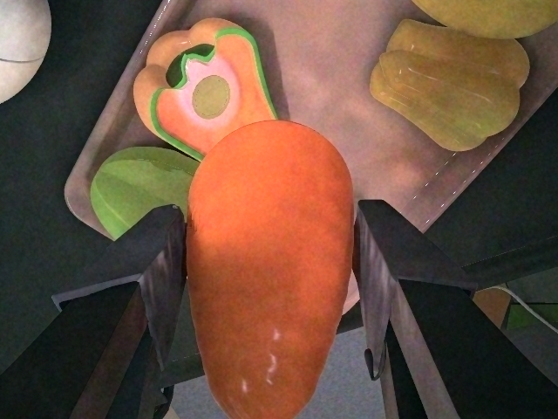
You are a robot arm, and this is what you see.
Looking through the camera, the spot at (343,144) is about 27.1 centimetres away.
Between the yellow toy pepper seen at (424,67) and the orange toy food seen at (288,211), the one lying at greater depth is the yellow toy pepper.
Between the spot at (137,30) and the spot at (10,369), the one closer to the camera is the spot at (10,369).
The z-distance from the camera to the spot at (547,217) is 31.2 centimetres.
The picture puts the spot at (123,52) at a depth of 24.0 centimetres.
